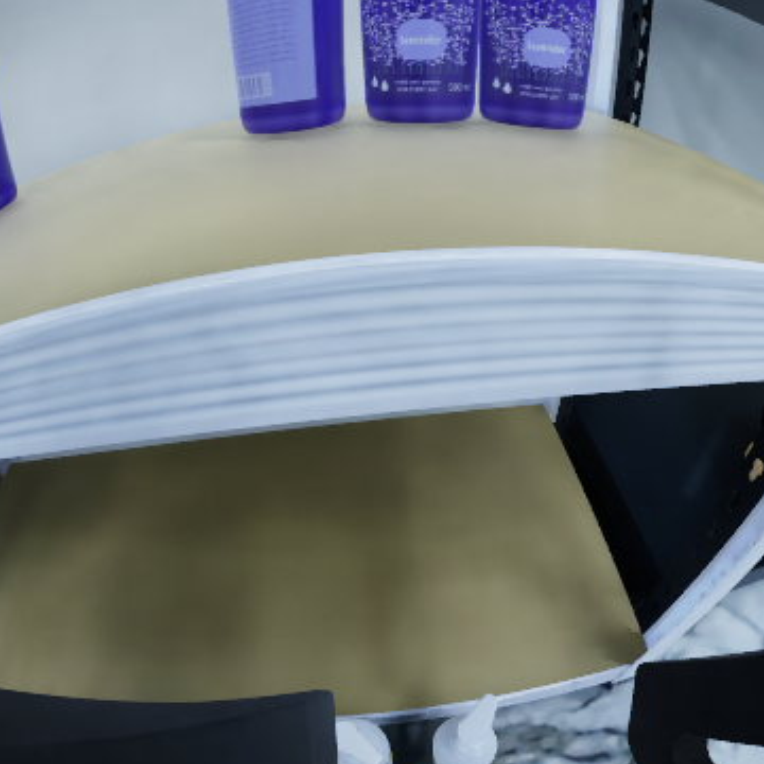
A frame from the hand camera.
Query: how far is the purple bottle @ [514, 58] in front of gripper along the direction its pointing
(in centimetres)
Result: 12.9
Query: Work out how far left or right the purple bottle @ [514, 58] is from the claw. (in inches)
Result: right: 1.7
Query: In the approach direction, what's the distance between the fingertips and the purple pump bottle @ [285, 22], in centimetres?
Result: 10.0
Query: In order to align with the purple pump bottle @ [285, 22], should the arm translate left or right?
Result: left
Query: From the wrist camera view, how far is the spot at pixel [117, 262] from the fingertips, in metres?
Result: 0.142
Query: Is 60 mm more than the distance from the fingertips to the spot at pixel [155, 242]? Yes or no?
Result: no
